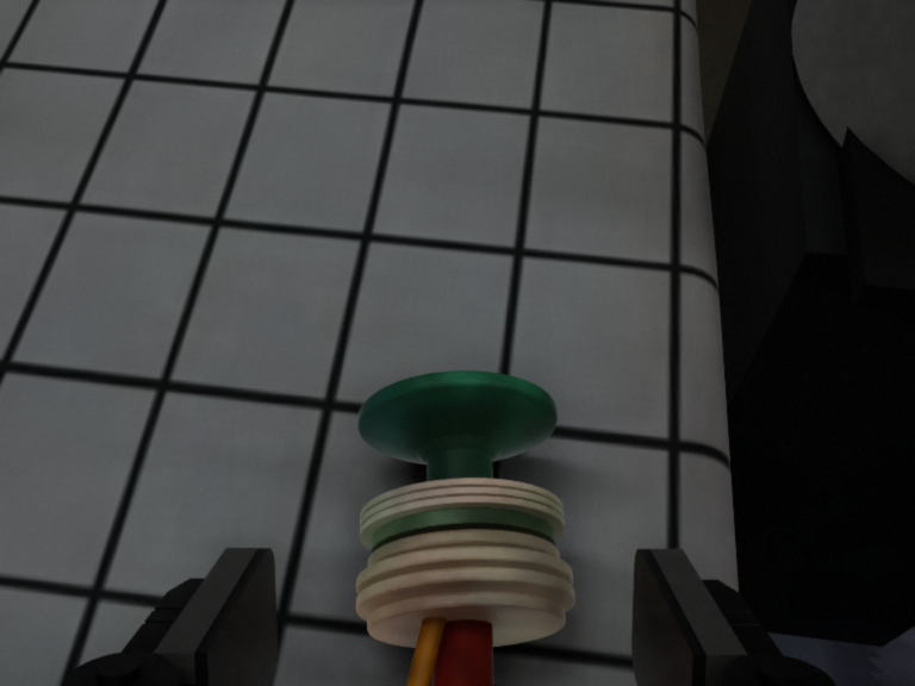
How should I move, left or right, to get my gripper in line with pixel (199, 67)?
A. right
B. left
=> B
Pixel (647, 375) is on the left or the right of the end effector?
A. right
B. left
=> A
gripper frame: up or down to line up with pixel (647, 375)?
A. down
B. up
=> B
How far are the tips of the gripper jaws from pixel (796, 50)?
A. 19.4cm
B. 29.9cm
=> A
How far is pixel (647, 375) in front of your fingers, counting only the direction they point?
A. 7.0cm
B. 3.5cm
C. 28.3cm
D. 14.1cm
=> A
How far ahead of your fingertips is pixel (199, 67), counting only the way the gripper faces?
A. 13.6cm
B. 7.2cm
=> A
